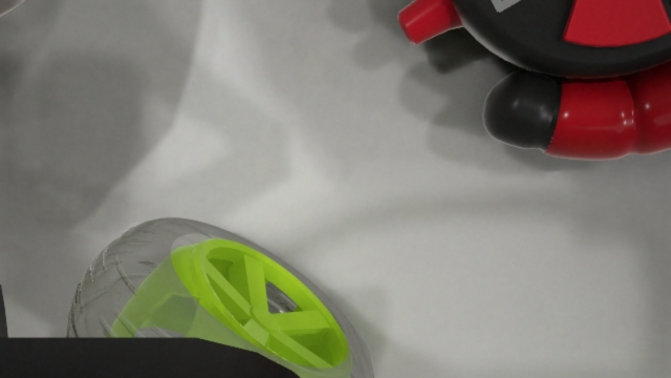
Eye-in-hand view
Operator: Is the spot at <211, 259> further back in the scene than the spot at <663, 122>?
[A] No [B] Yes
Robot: [B] Yes
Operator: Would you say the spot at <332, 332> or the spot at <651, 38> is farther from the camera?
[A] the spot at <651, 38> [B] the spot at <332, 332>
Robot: [B] the spot at <332, 332>
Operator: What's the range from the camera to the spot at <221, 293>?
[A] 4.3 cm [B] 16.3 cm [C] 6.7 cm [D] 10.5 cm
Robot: [B] 16.3 cm
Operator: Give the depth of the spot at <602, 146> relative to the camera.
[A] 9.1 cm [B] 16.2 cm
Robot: [B] 16.2 cm
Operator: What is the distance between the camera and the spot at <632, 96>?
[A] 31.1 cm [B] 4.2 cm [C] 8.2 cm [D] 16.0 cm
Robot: [D] 16.0 cm
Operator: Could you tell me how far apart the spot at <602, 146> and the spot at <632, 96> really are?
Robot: 1.2 cm
